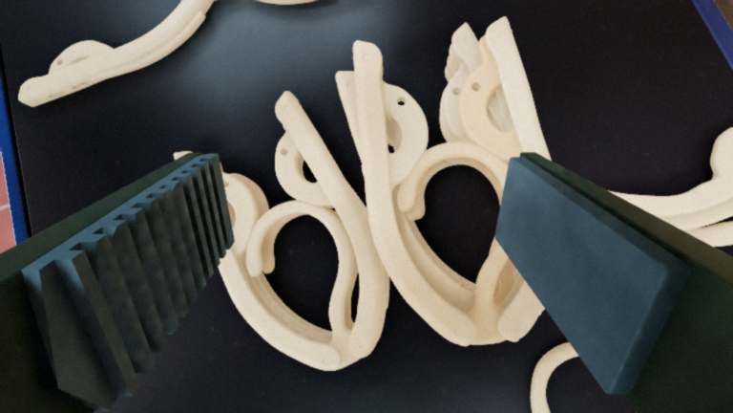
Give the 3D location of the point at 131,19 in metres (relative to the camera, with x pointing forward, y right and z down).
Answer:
(0.205, -0.145, -0.115)

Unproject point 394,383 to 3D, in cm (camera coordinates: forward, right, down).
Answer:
(15.9, 1.3, 8.5)

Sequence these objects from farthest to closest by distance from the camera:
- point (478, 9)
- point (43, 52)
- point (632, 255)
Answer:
point (43, 52) → point (478, 9) → point (632, 255)

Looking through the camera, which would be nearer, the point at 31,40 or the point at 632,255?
the point at 632,255

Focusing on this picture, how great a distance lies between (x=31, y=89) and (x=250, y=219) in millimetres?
159

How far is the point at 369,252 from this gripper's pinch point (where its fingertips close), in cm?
6.6

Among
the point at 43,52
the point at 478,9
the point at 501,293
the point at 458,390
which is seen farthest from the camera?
the point at 43,52

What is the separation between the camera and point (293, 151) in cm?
16.4

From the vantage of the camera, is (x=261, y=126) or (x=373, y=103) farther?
(x=261, y=126)

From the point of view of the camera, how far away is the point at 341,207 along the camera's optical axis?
0.152m

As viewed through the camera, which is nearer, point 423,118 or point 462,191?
point 423,118

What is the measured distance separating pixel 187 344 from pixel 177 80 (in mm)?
148

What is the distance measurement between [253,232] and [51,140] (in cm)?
14.8

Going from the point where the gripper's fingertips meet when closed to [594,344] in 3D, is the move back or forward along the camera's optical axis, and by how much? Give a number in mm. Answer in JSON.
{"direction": "back", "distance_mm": 33}

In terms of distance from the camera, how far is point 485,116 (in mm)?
136

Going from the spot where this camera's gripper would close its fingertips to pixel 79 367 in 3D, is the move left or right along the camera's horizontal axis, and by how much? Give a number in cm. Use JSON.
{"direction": "left", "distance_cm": 3.6}

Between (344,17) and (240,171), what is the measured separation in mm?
106

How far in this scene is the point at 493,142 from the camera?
134 mm

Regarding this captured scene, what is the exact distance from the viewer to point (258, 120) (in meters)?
0.187

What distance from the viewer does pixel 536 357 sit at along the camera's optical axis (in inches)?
6.12

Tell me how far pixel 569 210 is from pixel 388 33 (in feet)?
0.540

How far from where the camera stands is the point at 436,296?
124 millimetres

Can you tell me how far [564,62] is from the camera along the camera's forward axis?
176 mm

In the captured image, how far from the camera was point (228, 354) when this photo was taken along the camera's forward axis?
0.169 metres

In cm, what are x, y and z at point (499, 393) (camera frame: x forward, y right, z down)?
(15.5, 6.2, 8.7)

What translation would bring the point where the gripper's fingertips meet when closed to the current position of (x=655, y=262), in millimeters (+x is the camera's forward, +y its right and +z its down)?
(-44, 36, 8)

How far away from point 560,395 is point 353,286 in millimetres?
107
